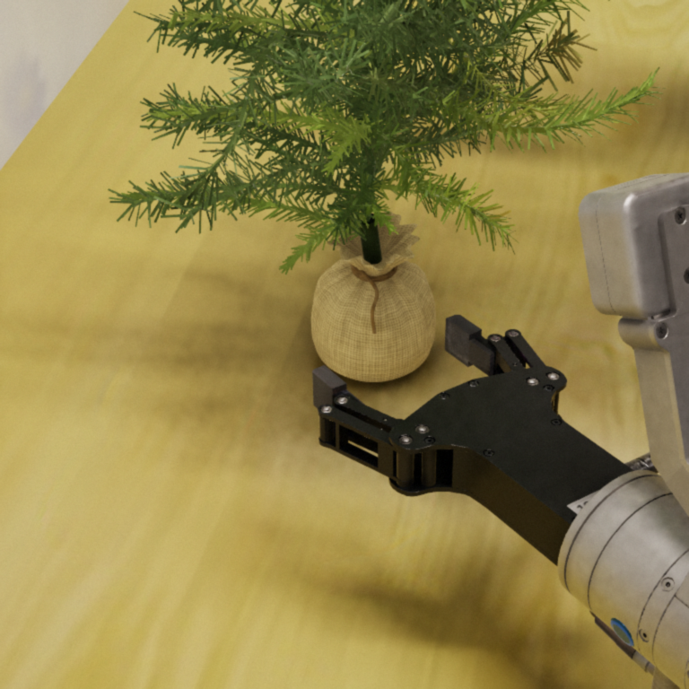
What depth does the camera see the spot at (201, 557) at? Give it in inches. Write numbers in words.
twenty-five inches

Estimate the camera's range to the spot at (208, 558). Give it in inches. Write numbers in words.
twenty-five inches

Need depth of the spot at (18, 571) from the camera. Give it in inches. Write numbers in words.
twenty-five inches

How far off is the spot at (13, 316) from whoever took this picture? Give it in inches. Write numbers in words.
thirty inches

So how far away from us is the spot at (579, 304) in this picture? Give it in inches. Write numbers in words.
thirty inches

